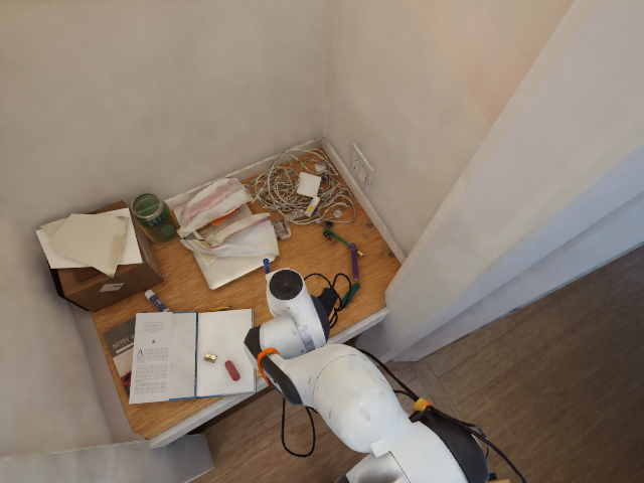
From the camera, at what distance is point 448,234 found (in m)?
0.75

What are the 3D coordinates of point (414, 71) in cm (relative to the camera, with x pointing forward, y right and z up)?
(82.9, 18.6, 34.3)

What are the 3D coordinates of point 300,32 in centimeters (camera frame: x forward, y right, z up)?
(100.2, -5.3, 51.2)

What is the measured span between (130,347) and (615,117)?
1.19 m

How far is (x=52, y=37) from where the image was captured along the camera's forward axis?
2.412 ft

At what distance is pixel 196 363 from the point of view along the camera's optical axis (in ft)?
3.69

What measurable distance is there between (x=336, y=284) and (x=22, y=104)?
0.88 meters

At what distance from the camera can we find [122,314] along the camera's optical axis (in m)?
1.19

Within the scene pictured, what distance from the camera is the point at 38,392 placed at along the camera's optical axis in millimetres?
830

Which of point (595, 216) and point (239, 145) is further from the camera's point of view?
point (239, 145)

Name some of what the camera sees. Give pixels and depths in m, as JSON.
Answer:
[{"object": "papers", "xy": [133, 252], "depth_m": 1.075}, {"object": "brown cardboard box", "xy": [91, 292], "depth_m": 1.077}, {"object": "white square box", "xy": [306, 186], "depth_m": 1.342}, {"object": "paper", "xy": [92, 244], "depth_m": 1.071}, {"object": "silver laptop", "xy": [222, 271], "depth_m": 1.246}, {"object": "tangled white cables", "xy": [322, 167], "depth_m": 1.393}]

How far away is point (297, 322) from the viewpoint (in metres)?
0.83

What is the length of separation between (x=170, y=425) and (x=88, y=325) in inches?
14.82

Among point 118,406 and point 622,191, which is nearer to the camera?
point 622,191

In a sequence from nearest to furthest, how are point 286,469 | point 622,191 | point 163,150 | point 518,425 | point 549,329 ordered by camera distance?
point 622,191, point 163,150, point 286,469, point 518,425, point 549,329

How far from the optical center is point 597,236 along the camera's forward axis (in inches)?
24.82

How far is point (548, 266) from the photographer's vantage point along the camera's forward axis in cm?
74.7

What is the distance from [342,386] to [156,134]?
816 millimetres
